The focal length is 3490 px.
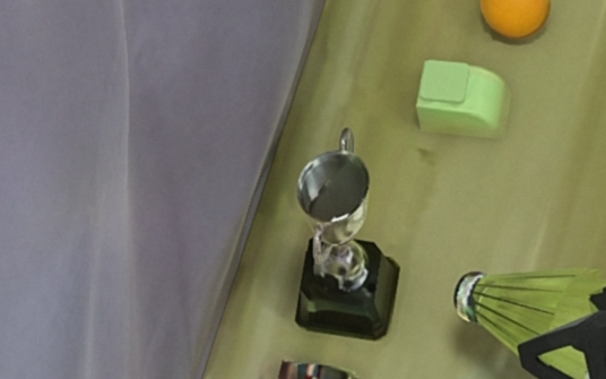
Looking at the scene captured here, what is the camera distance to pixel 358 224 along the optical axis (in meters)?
1.988

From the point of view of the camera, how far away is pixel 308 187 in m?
1.989

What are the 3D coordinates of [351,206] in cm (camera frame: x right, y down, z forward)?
(2.8, 1.0, 201.9)

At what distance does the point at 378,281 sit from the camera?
2.070 m

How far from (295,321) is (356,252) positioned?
0.067 metres

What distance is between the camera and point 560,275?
196.5 cm

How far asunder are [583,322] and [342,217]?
15.6cm

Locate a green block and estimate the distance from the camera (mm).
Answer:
[469, 108], 2131 mm

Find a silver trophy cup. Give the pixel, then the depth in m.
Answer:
(356, 274), 2.056 m

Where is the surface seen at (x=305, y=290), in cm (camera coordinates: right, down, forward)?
(0.2, 6.0, 206.7)

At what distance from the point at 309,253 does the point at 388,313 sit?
6.1 centimetres

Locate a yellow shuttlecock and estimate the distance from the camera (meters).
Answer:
(496,300), 1.988 meters

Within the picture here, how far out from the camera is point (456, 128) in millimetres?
2144

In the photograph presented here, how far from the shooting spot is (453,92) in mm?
2132

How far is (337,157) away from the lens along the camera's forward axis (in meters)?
1.986

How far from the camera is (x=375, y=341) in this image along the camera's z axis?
2081 millimetres
